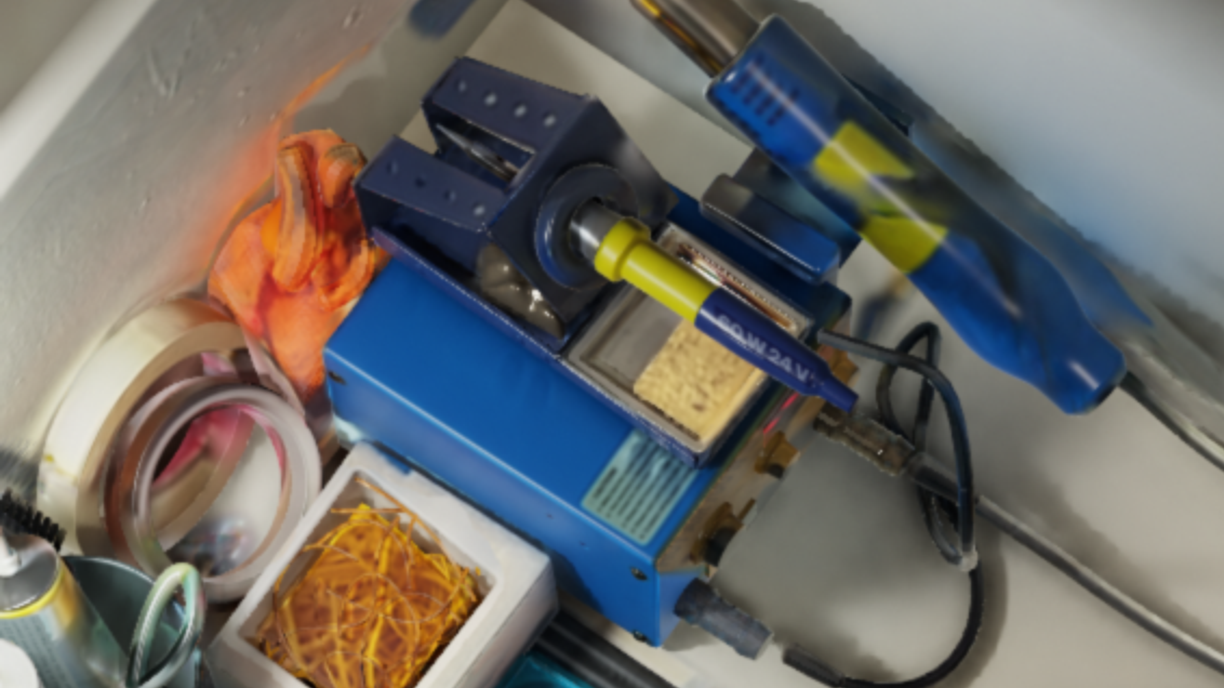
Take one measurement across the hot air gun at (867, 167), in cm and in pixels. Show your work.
Real span: about 4.2 cm
Edges: (829, 209), (901, 132)
Span in pixels = sqrt((901 - 829)^2 + (209 - 132)^2) = 105 px
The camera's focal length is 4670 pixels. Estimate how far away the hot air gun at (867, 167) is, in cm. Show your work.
Distance from the camera = focal length * real span / span in pixels = 4670 * 4.2 / 105 = 186.8 cm
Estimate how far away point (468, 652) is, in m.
1.880
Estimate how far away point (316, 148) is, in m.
1.871
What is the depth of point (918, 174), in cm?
187.3
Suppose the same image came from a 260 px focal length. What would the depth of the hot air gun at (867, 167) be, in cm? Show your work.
Distance from the camera = focal length * real span / span in pixels = 260 * 4.2 / 105 = 10.4 cm
